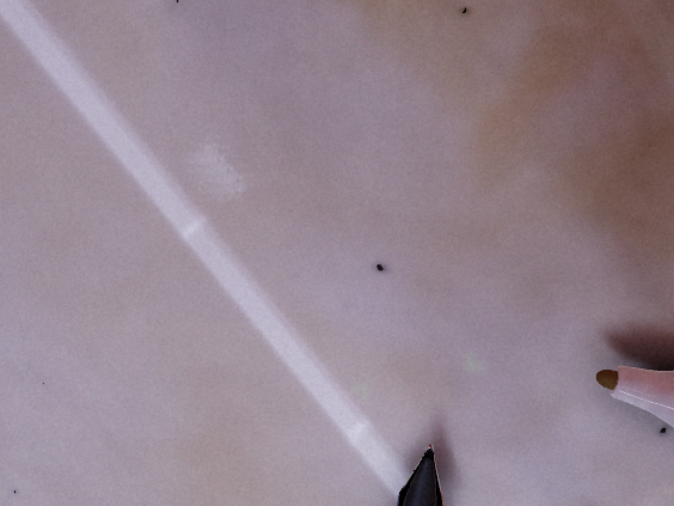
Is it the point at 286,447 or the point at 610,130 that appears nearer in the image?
the point at 610,130

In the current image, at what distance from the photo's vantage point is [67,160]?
132 millimetres

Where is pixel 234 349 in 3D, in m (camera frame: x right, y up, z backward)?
(-0.014, -0.013, -0.141)

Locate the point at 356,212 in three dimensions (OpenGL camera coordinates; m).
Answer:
(0.002, 0.005, -0.131)

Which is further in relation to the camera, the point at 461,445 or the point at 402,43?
the point at 461,445

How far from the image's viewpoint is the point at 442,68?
122mm

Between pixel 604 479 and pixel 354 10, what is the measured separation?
0.239ft

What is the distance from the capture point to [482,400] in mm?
141

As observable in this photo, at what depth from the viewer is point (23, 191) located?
13.5 cm

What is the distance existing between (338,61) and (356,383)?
4.4cm

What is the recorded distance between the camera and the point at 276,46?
123mm

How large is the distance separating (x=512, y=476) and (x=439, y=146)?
5.0 centimetres

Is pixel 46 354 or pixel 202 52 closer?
pixel 202 52

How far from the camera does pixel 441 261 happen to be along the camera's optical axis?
13.3 cm

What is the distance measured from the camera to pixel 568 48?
0.119m

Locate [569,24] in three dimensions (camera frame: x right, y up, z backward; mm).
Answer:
(27, 26, -118)

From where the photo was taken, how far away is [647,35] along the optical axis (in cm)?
11.8

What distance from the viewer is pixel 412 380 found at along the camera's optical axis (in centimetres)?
14.1

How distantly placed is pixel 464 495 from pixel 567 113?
0.189 ft

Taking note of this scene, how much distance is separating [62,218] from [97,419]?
0.101 ft
